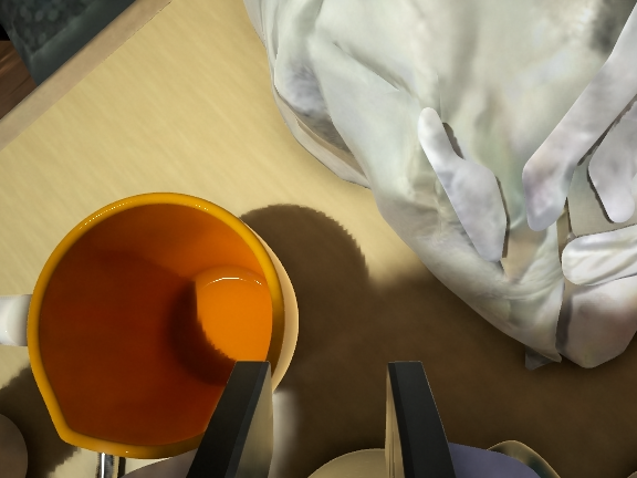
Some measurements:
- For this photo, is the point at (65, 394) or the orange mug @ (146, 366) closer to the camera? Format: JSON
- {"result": "point at (65, 394)"}
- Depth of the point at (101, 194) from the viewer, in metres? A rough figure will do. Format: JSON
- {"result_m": 0.28}
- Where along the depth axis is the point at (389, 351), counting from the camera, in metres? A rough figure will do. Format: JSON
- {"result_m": 0.24}
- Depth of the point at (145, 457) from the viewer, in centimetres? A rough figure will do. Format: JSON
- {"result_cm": 16}
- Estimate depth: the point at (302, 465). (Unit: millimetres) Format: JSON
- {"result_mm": 236}
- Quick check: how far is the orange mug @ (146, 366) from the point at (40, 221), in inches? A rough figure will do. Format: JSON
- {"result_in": 5}
